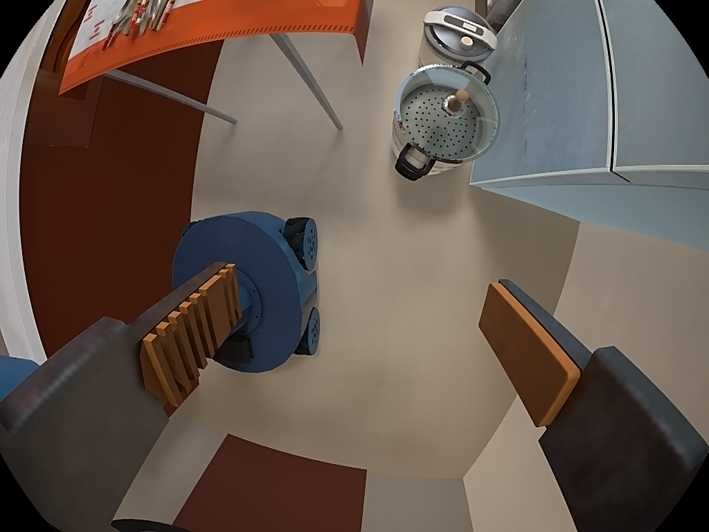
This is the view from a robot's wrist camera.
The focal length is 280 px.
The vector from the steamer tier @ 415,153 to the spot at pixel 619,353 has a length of 68.7 cm.
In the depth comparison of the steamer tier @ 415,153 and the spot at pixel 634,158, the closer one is the spot at pixel 634,158.
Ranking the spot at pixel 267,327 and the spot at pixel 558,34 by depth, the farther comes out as the spot at pixel 267,327.
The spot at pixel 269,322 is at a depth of 85.8 cm.
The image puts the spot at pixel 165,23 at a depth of 22.9 cm.
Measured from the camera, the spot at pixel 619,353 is 2.9 cm away.
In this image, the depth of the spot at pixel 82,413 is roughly 2.0 cm.
